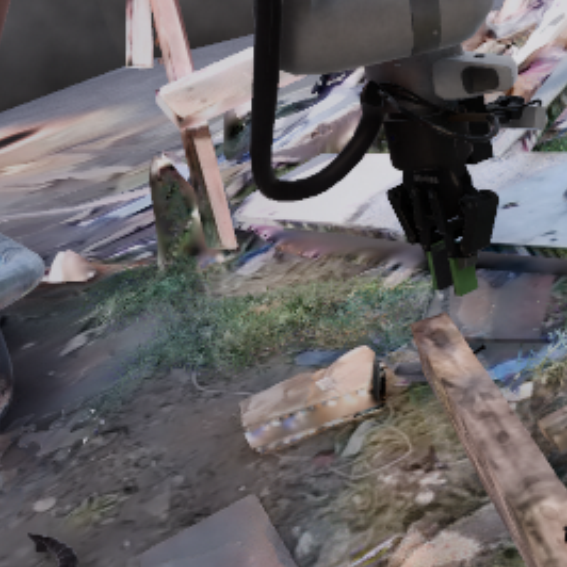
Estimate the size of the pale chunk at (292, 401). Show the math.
Physical size ≈ 14.2 cm
Endpoints: (242, 419), (381, 371)
Apparent size = sqrt((381 - 242)^2 + (419 - 371)^2) = 147 px
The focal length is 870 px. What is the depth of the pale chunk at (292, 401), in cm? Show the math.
Depth = focal length * physical size / apparent size = 870 * 14.2 / 147 = 84.0 cm
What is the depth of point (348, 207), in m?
1.227
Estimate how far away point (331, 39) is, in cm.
62.9
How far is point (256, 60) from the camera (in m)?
0.614
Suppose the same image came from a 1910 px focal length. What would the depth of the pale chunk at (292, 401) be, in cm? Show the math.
Depth = focal length * physical size / apparent size = 1910 * 14.2 / 147 = 184.5 cm
